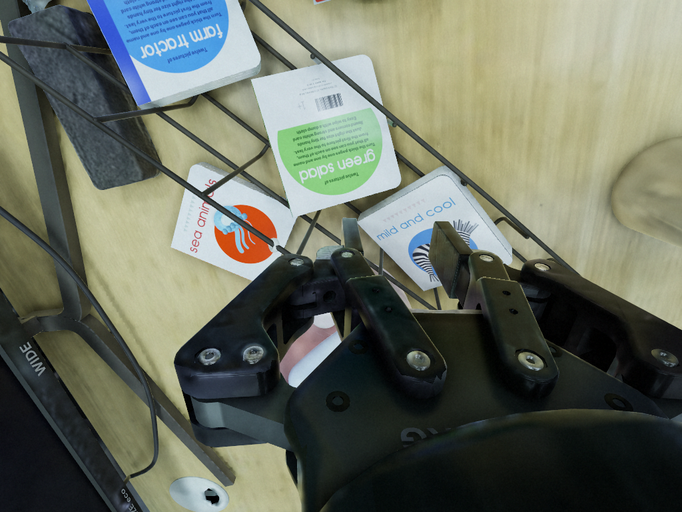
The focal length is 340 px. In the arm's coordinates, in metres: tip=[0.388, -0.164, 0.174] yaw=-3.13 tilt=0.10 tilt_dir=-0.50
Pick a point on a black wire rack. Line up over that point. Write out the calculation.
Black wire rack: at (32, 78)
Going straight down, the gripper lands at: (383, 187)
Offset right in the image ≈ -0.192 m
Offset up in the image ≈ 0.065 m
Image right, in the arm's axes = (cos(yaw), sin(yaw)) = (cos(-3.13), sin(-3.13)) = (-1.000, -0.012)
Image up, in the arm's axes = (-sin(yaw), cos(yaw)) = (0.012, -1.000)
Move = offset right × image right + offset up × image up = -0.192 × (-1.000, -0.012) + 0.065 × (0.012, -1.000) = (0.193, -0.063) m
Target = tip + move = (0.388, -0.164) + (0.193, -0.063) = (0.581, -0.227) m
Length of the move = √(0.193² + (-0.063)²) = 0.203 m
Lined up before the move (within 0.02 m)? 0.203 ≥ 0.02, so no
